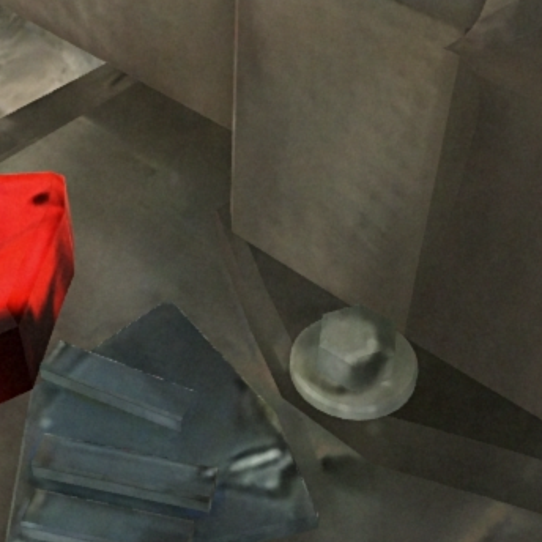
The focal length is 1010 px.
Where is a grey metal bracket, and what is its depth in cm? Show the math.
Location: (125, 486)
Opposite edges: (14, 484), (269, 405)
Size in pixels = sqrt((269 - 14)**2 + (484 - 405)**2) = 267 px
True size ~ 6.5 cm
Depth = focal length * true size / size in pixels = 1010 * 6.5 / 267 = 24.6 cm
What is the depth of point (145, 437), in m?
0.25
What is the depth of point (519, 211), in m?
0.22
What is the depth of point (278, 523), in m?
0.23
